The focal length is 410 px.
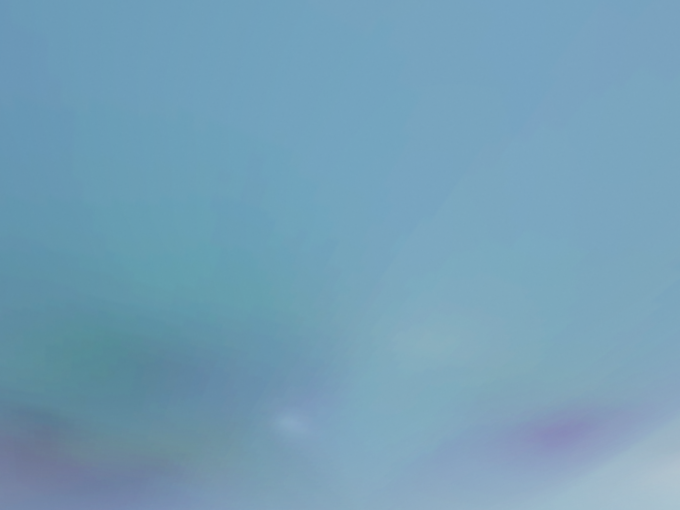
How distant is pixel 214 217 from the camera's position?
0.830ft

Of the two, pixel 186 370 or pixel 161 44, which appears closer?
pixel 161 44

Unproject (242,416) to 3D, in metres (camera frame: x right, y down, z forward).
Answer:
(-0.096, 0.160, 0.399)

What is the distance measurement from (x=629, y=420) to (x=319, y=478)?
1.162 ft

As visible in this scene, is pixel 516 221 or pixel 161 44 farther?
pixel 516 221

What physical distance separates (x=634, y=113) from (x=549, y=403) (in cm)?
29.9

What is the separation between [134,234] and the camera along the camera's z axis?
257 mm

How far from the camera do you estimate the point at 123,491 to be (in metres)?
0.492

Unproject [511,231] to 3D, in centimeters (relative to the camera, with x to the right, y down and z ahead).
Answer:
(11.4, -1.6, 27.3)

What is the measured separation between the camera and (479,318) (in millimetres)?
326

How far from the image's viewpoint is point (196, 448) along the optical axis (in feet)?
1.426

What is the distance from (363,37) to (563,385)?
36.5cm

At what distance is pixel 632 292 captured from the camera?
0.317 meters

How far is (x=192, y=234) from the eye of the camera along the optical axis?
0.260 meters

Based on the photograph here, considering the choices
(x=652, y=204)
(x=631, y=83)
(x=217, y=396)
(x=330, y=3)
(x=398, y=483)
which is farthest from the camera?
(x=398, y=483)

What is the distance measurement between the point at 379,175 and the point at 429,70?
6.2 cm

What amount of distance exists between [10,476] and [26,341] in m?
0.265

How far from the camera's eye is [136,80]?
0.200 m

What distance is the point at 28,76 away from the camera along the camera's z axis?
0.643 feet

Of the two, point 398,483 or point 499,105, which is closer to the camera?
point 499,105

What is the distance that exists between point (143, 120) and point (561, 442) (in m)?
0.523

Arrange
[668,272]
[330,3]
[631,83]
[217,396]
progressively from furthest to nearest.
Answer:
[217,396] > [668,272] > [631,83] > [330,3]

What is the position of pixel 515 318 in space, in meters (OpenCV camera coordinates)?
(0.141, 0.051, 0.329)
